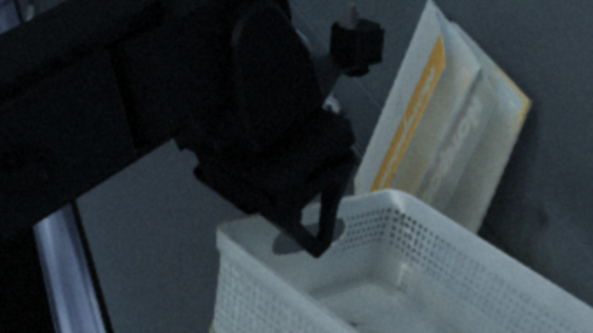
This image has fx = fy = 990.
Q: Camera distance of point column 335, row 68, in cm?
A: 61.4
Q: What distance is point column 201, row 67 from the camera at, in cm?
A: 51.0
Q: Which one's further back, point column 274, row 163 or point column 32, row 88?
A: point column 274, row 163
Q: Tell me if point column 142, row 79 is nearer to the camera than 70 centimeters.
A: yes
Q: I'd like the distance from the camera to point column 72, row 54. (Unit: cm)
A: 45.8
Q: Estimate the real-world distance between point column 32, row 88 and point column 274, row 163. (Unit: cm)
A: 16.9
